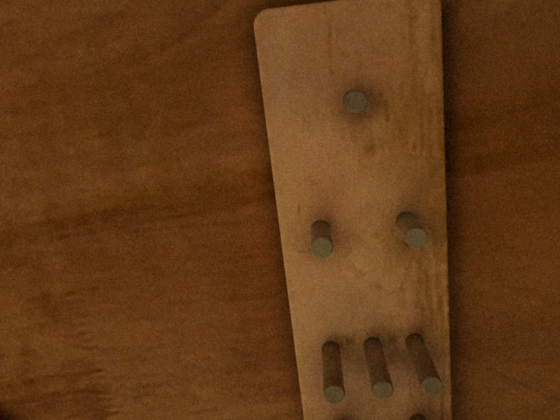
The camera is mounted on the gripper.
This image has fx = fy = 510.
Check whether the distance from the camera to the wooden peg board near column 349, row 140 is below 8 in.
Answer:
yes
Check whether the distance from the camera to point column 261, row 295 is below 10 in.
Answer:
yes
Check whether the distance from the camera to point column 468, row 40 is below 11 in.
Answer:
yes
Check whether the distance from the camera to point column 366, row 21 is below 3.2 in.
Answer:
no
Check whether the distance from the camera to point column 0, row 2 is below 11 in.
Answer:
yes
